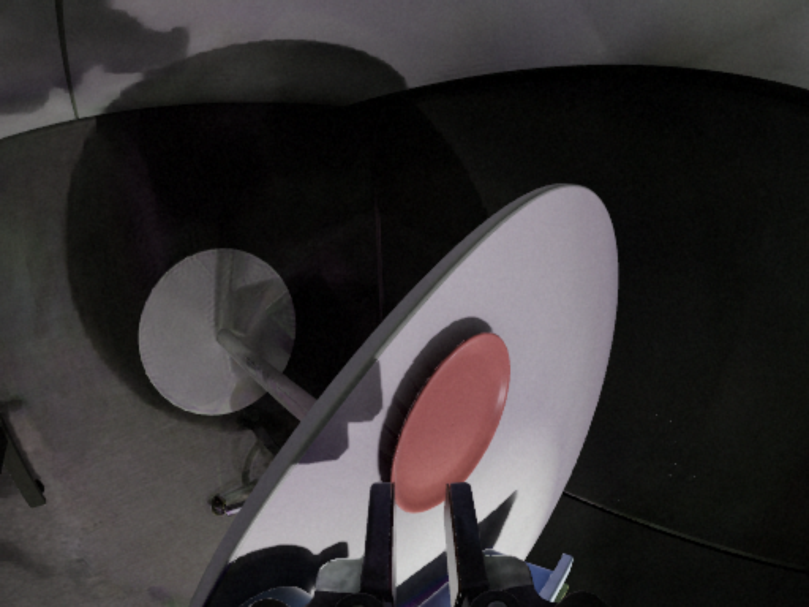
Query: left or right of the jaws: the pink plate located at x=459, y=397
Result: Right
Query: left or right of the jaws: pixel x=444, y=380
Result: Right
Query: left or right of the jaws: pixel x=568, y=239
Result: Right
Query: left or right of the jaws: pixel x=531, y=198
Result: Right
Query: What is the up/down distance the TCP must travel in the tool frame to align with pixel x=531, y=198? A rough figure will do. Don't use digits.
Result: Eight centimetres up
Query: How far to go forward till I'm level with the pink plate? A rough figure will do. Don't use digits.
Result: Seven centimetres
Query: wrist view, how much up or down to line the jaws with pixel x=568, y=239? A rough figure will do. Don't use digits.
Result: Five centimetres up
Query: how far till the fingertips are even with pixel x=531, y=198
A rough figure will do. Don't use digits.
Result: Thirteen centimetres
